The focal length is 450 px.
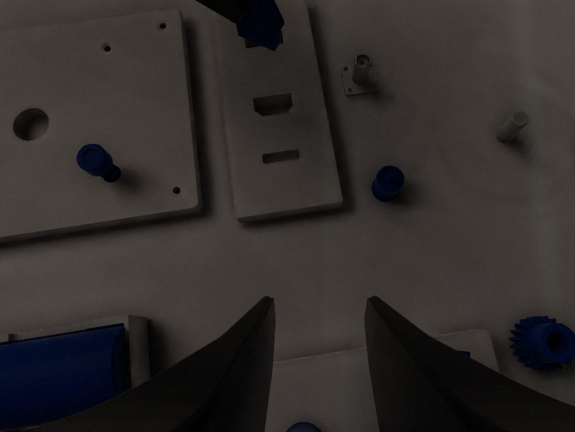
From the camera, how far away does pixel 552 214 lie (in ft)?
0.673

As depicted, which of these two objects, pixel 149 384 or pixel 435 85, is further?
pixel 435 85

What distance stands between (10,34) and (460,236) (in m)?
0.247

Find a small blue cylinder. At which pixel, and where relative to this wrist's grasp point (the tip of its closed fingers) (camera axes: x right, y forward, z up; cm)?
(99, 161), offset (-8.9, 6.9, 4.9)

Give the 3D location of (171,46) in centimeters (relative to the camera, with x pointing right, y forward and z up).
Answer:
(-5.8, 23.2, 8.6)

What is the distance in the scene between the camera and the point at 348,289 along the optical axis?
0.662 feet

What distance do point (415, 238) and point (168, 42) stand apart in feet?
0.516

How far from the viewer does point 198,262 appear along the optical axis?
20.9 centimetres

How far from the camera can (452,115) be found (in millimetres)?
221

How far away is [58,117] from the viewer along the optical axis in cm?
22.5

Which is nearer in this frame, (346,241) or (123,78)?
(346,241)

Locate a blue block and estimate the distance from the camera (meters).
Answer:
[256,25], 0.187 meters

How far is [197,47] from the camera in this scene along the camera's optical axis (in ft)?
0.788

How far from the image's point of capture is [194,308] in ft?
0.669

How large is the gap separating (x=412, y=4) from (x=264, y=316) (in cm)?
20.6

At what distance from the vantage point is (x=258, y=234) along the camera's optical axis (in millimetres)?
211

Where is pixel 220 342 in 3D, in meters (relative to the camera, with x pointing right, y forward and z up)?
(-0.012, 0.083, -0.023)

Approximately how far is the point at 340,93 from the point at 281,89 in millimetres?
30

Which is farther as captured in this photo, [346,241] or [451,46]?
[451,46]
